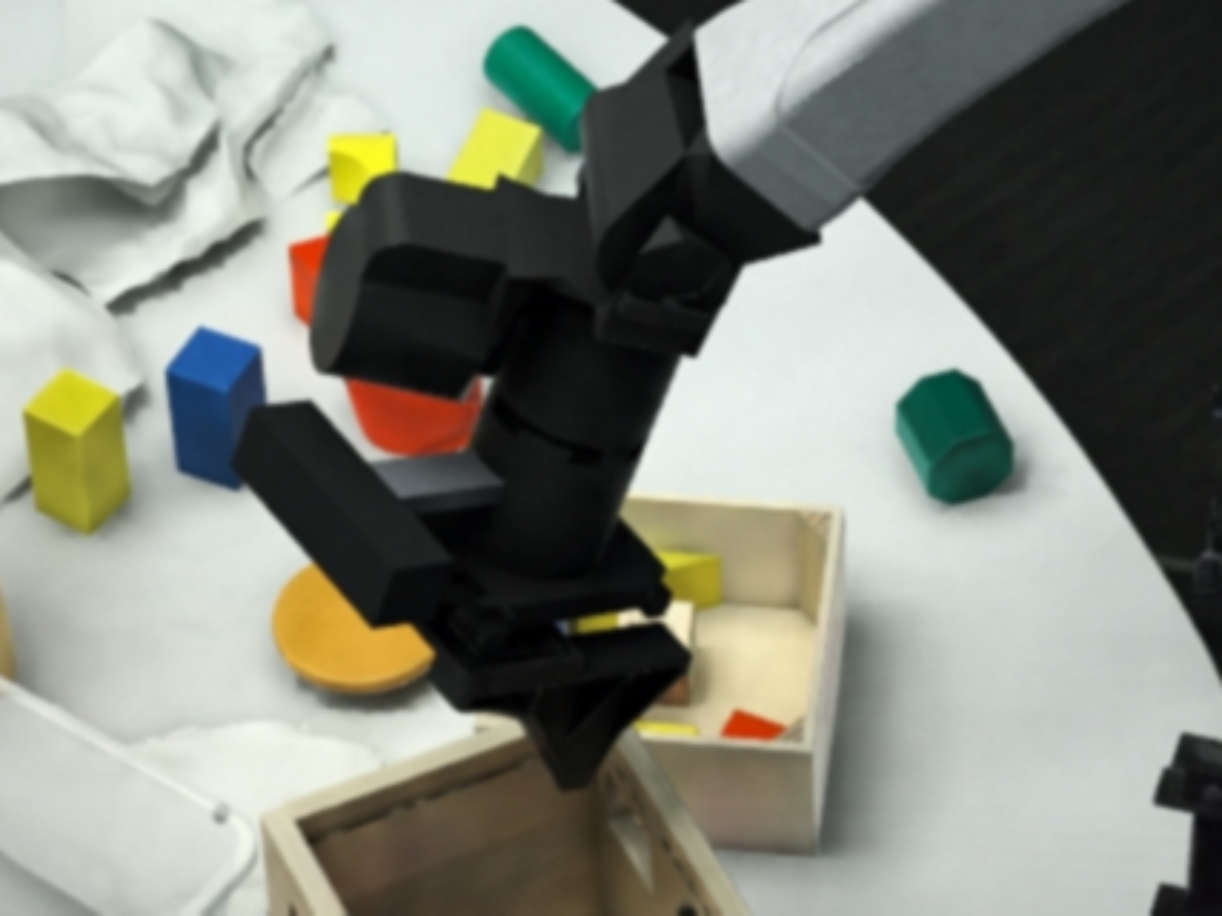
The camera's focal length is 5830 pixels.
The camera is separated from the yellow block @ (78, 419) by 8 feet.
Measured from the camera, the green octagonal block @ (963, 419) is 8 feet away.
